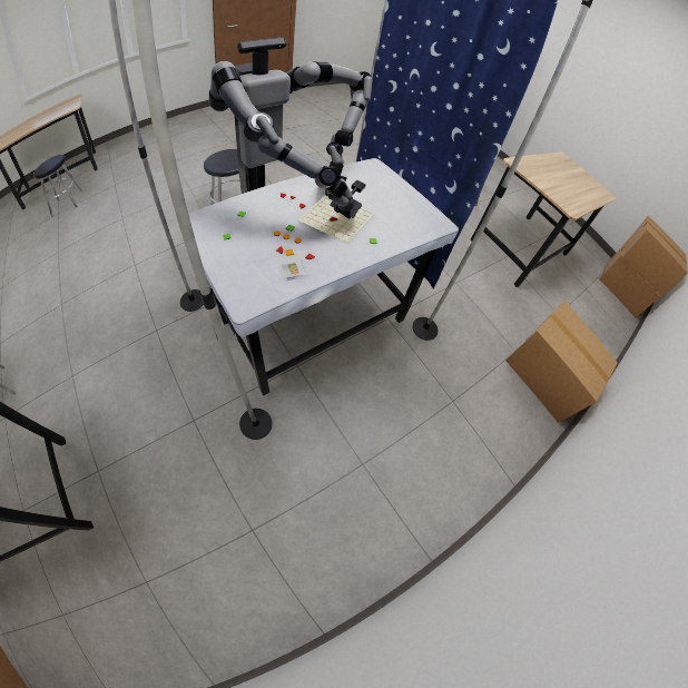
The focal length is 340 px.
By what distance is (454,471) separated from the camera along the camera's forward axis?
158.4 cm

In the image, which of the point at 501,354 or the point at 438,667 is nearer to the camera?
the point at 438,667

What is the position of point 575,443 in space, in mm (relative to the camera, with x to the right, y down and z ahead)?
(1183, 505, 1438)

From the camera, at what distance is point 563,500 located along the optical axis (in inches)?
39.25

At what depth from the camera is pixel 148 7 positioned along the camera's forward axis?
21.3 centimetres

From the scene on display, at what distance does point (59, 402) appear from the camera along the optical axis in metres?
1.462

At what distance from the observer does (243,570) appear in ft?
4.079

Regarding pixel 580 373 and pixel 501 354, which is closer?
pixel 580 373

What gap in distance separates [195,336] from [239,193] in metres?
1.303

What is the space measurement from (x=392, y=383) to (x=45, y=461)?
197.9 cm

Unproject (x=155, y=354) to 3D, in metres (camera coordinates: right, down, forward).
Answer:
(-1.033, 0.056, 1.693)

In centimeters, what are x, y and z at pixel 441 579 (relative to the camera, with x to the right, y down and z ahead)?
(38.9, 92.9, 110.5)

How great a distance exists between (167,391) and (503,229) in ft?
9.037

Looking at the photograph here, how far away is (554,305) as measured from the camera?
2.250 meters

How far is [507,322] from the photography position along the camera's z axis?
2097 millimetres

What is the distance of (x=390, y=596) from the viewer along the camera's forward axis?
1215mm

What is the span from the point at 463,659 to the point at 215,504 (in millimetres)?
1209

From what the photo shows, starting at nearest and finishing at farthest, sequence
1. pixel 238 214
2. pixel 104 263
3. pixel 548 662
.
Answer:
pixel 548 662 → pixel 238 214 → pixel 104 263

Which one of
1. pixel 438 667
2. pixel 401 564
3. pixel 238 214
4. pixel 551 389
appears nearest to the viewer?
pixel 438 667

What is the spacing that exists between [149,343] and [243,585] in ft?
4.413

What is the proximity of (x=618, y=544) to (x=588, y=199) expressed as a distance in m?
2.170

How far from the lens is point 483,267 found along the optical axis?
232.0cm

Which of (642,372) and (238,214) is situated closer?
(238,214)
